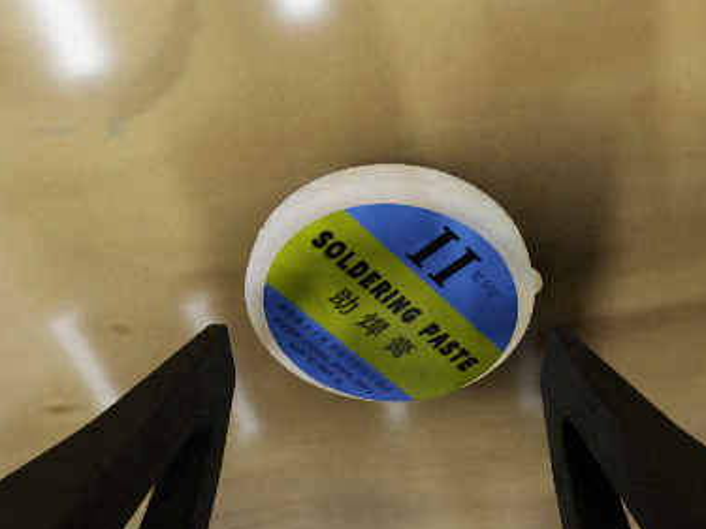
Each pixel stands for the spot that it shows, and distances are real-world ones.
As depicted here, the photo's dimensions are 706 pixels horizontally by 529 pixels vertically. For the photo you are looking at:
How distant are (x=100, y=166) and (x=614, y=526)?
0.335 ft

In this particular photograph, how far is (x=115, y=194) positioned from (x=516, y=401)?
96 millimetres

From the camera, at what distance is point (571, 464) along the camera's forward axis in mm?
97

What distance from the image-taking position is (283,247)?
10.7cm

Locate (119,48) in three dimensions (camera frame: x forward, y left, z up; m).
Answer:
(0.095, 0.037, 0.034)

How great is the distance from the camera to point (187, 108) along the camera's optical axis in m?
0.100

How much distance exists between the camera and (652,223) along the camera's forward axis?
10.8cm

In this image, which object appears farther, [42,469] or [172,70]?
[172,70]

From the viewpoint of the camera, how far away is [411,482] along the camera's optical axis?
161mm

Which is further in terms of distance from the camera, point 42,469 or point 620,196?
point 620,196

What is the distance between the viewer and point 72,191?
112 mm

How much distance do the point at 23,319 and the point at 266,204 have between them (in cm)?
6.1

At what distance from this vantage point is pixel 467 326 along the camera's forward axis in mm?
114

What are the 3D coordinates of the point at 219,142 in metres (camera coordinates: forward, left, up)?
(0.104, 0.023, 0.021)

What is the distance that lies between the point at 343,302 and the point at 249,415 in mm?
50

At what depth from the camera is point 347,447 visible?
0.503ft
